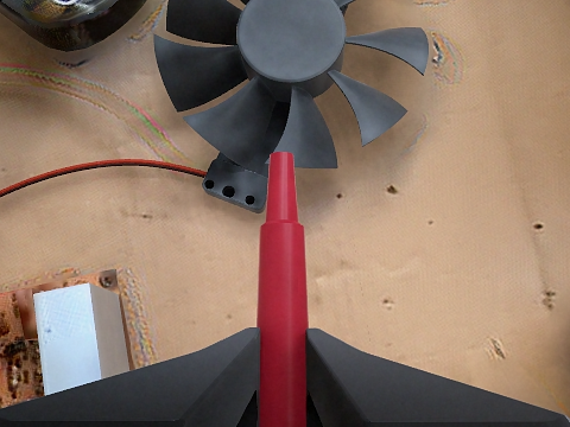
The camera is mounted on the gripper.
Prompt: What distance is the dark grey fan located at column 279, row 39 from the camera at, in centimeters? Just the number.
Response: 20.0

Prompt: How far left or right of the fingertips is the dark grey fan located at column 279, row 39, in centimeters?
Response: left: 0.2

